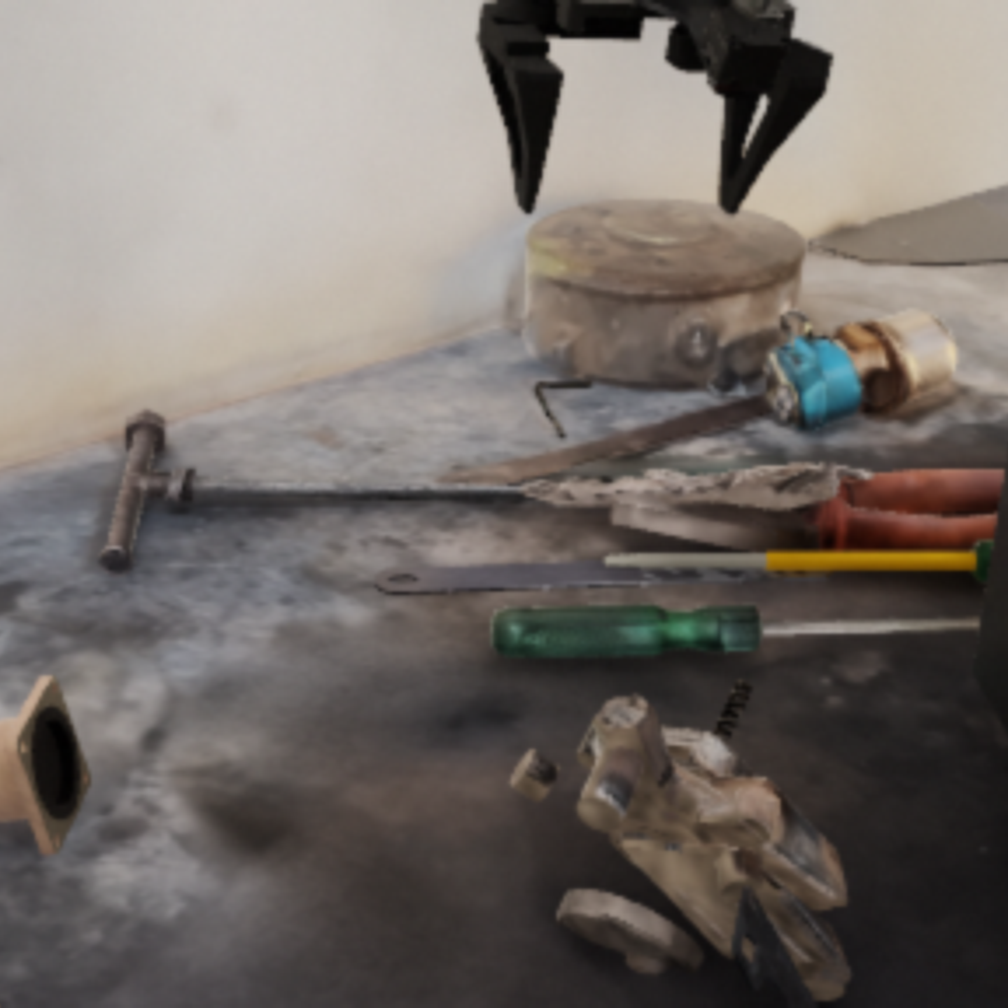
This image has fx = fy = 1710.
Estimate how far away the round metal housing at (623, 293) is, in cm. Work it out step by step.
Real size ~ 14.5 cm
Edge pixels: (525, 288), (797, 302)
Apparent size = sqrt((797 - 525)**2 + (302 - 288)**2) = 272 px
Depth = focal length * real size / apparent size = 1710 * 14.5 / 272 = 91.2 cm
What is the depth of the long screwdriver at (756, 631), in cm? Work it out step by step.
Real size ~ 16.4 cm
Edge pixels: (490, 631), (919, 631)
Apparent size = 919 - 490 = 429 px
Depth = focal length * real size / apparent size = 1710 * 16.4 / 429 = 65.4 cm
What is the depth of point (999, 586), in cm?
53.0
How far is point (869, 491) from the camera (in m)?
0.739
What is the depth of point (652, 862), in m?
0.472
